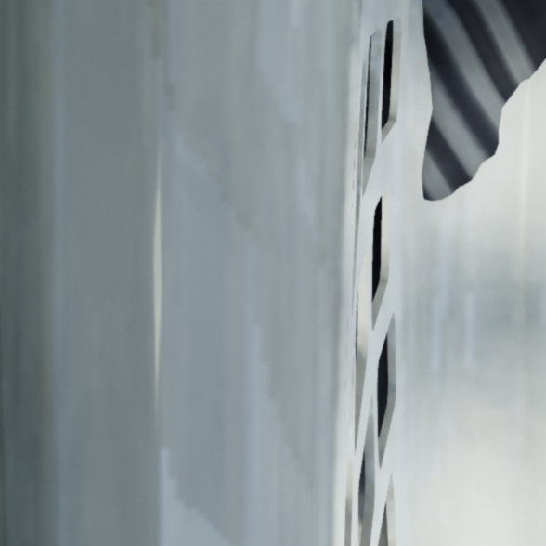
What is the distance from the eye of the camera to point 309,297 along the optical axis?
0.242ft

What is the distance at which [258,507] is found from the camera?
2.93 inches

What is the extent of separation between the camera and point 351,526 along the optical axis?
0.164 metres

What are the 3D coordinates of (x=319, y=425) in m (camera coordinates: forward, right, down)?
(0.077, 0.003, 0.008)

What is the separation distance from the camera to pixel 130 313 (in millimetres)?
71

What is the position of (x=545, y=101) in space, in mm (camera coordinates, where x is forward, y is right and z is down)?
(332, 66, -41)

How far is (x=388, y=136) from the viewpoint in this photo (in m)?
0.279

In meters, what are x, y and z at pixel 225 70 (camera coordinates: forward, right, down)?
(0.069, -0.002, -0.010)

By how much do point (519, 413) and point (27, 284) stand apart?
29.0 centimetres

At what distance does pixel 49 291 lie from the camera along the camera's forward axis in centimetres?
7.1

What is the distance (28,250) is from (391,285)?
0.767ft

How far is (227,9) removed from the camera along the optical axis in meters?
0.068

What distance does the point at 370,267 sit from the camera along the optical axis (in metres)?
0.241

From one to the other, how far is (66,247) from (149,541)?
0.054 ft

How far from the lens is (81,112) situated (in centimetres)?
6.9
